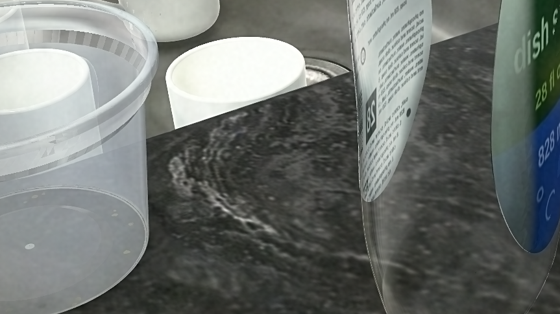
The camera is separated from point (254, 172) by 53.2 centimeters.
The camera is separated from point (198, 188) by 52.5 centimeters.
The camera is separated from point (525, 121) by 38.2 centimeters.
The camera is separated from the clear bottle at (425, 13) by 35.2 centimeters.
